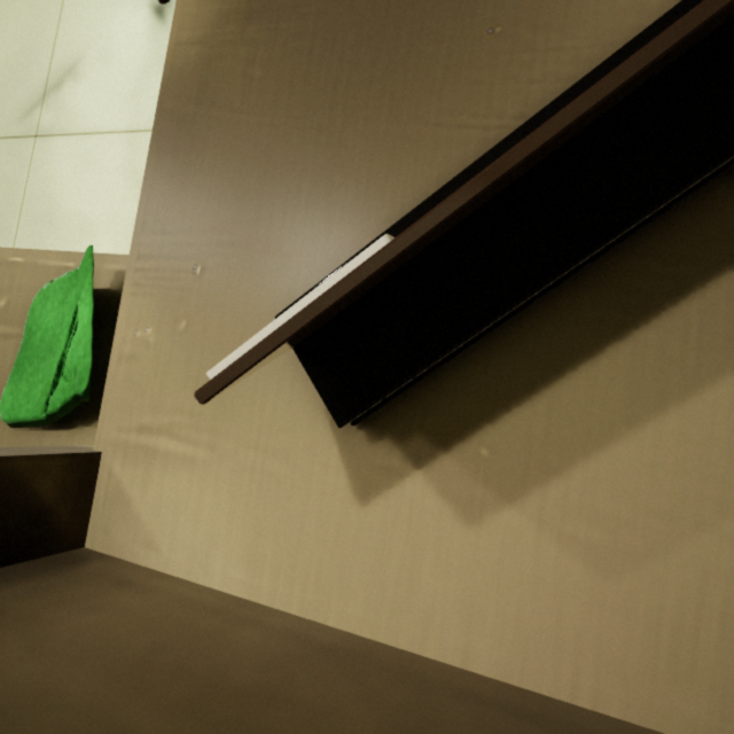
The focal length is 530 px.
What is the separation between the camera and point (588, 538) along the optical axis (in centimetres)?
24.2

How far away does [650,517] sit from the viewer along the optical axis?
0.235 m

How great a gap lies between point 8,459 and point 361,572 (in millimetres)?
200

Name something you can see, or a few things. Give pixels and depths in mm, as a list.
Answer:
- desk calendar (570, 159): 243 mm
- green cloth (51, 365): 440 mm

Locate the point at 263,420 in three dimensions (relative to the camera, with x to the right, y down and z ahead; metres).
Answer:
(-0.060, 0.031, 0.307)

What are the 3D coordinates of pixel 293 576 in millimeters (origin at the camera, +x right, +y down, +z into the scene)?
(-41, 115, 290)

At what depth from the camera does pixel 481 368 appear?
0.268m

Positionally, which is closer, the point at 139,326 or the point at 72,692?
the point at 72,692

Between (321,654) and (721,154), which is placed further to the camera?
(321,654)

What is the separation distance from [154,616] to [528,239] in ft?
0.840

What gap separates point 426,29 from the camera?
0.987 feet

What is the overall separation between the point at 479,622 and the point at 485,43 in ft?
0.988

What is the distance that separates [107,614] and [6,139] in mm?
1840

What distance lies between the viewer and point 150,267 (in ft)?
1.146

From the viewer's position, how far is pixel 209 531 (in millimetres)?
311

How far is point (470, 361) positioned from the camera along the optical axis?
0.270 meters

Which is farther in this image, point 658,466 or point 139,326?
point 139,326

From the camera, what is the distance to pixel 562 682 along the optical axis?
0.239 meters
